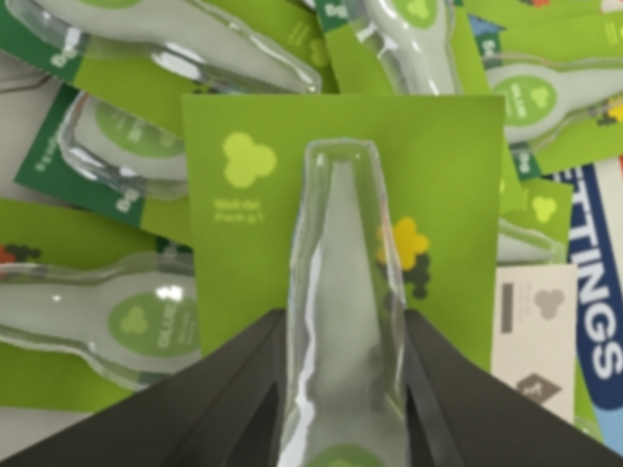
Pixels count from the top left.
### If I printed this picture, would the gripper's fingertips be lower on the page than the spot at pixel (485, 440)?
no

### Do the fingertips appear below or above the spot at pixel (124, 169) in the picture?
below

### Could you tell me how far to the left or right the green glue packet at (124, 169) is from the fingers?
left 70 millimetres

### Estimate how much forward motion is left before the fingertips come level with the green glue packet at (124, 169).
approx. 67 millimetres

